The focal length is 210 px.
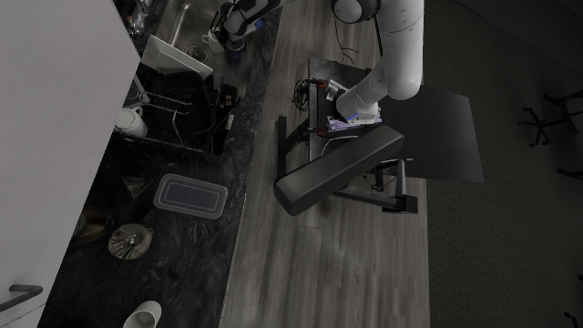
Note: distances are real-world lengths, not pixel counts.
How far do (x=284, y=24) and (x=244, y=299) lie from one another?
8.217 feet

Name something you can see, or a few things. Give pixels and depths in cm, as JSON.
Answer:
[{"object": "clear plastic lid", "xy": [207, 197], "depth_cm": 80.4}]

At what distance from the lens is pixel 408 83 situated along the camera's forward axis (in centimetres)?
67.4

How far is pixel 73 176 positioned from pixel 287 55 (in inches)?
84.65

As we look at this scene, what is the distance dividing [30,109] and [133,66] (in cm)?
20.5

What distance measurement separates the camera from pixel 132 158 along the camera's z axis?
0.754 meters

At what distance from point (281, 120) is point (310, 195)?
169.3cm

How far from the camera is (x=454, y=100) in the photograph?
4.685ft

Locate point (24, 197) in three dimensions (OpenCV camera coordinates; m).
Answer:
(-0.277, 0.034, 0.222)

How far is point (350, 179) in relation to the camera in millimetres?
237

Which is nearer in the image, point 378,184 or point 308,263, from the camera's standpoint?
point 308,263

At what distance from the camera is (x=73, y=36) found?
0.238m

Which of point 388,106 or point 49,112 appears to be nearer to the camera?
point 49,112

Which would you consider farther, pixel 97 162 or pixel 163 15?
pixel 163 15

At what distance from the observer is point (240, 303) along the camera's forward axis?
5.059ft

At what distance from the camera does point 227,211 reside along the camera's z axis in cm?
81.8

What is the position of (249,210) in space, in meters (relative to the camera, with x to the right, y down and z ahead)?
(-0.334, 0.370, 1.694)

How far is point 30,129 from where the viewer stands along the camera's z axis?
0.212 m
